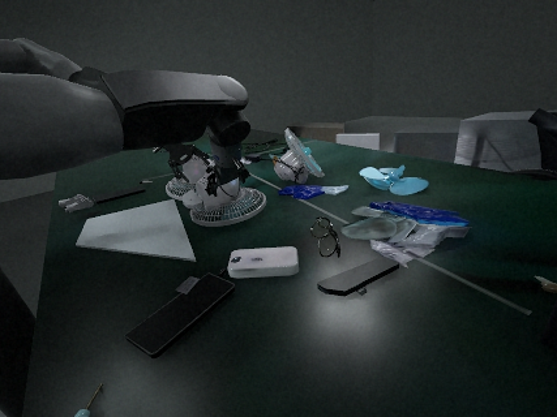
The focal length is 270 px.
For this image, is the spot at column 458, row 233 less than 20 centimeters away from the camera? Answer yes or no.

No.

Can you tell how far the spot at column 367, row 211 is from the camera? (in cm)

65.2

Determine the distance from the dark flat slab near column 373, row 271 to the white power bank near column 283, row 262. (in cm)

16.2

